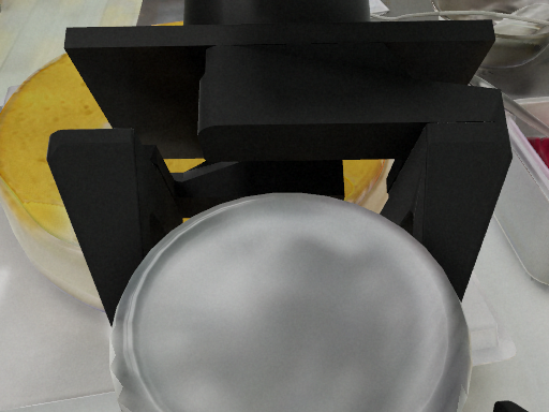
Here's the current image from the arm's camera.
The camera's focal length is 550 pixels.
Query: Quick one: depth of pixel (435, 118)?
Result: Around 124 mm
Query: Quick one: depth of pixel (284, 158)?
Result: Around 140 mm
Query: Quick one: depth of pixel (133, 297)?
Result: Around 95 mm
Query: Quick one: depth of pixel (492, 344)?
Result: Around 298 mm
